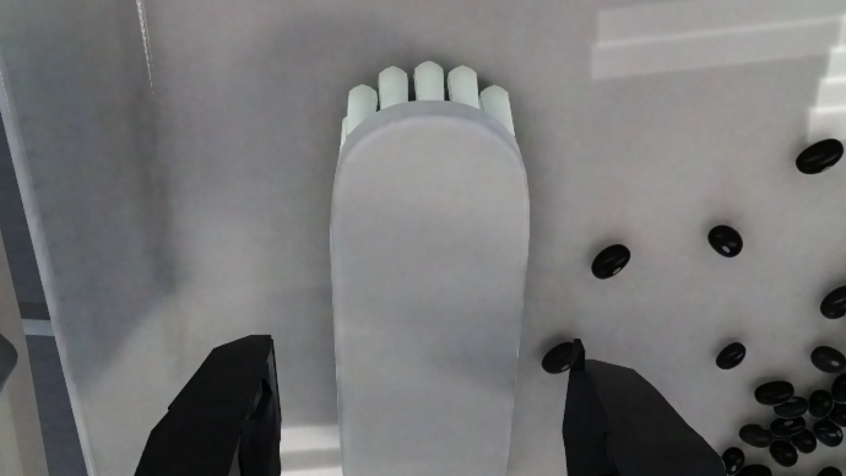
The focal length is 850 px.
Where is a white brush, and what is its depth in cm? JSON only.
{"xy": [438, 334], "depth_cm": 16.1}
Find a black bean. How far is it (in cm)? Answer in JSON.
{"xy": [811, 160], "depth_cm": 16.7}
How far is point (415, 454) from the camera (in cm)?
17.8
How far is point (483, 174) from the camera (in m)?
0.143
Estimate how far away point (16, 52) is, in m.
0.129
